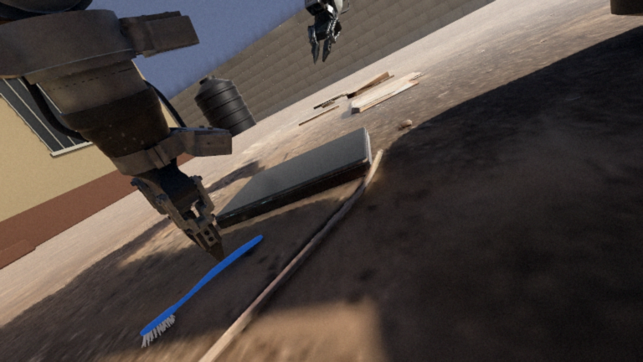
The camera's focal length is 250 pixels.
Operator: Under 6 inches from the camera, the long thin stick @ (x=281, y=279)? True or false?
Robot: false
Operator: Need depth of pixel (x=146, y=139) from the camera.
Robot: approximately 8.4 inches
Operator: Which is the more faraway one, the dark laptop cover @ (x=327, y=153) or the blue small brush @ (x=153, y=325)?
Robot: the dark laptop cover
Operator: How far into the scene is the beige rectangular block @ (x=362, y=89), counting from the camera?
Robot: approximately 57.4 inches
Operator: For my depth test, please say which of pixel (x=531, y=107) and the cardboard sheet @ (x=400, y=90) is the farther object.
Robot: the cardboard sheet @ (x=400, y=90)
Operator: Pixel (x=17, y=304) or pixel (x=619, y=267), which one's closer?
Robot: pixel (x=619, y=267)
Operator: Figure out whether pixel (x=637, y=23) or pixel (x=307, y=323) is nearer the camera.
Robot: pixel (x=307, y=323)
